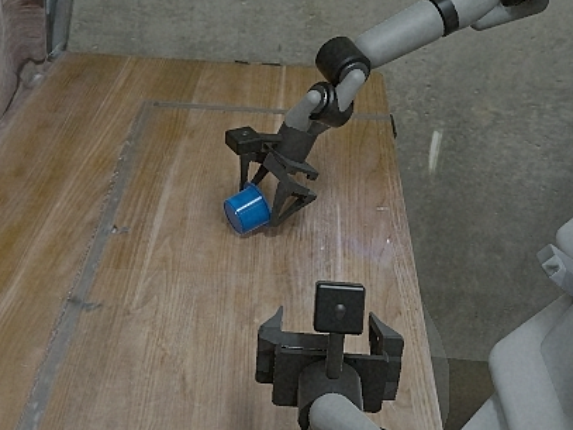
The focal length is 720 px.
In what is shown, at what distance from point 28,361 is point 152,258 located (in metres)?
0.24

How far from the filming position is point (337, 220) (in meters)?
1.16

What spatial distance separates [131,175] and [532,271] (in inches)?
45.73

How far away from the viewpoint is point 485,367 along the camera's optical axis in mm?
2113

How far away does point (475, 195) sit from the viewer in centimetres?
180.2

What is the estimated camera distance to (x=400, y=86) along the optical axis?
64.89 inches

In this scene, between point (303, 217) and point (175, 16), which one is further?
point (175, 16)

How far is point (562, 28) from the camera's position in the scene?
5.090 feet

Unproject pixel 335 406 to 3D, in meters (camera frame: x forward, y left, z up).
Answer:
(0.602, -0.040, -0.156)

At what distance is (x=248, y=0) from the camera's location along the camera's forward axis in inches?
61.13

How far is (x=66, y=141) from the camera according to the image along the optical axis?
1.31 m

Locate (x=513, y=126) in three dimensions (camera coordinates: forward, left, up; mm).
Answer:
(1689, -522, 205)

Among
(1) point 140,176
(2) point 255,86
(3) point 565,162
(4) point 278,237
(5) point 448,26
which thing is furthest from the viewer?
(3) point 565,162

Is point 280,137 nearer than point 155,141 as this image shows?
Yes

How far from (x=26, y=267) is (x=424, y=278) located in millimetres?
1198

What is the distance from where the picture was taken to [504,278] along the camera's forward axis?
6.379 ft

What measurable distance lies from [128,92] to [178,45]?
8.20 inches
